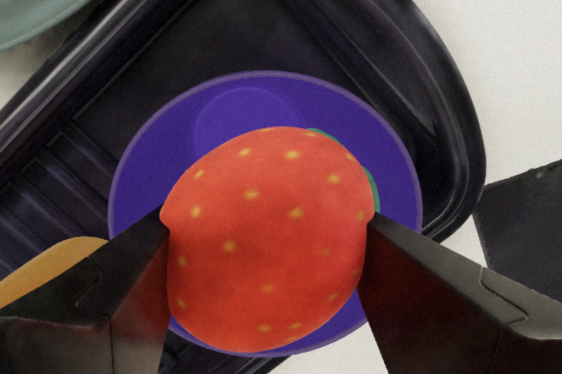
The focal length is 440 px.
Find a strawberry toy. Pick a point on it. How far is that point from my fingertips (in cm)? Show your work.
Where the fingertips would meet: at (259, 224), depth ~ 10.9 cm
Strawberry toy: at (247, 273), depth ~ 8.1 cm
Forward = object depth - fingertip depth = 8.1 - 10.9 = -2.8 cm
Right of the fingertips ~ -0.5 cm
Down from the fingertips ~ 0.3 cm
Distance = sqrt(forward**2 + right**2 + down**2) = sqrt((-2.8)**2 + (-0.5)**2 + 0.3**2) = 2.9 cm
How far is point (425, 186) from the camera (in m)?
0.179
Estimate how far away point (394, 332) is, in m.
0.082
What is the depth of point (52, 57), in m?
0.157
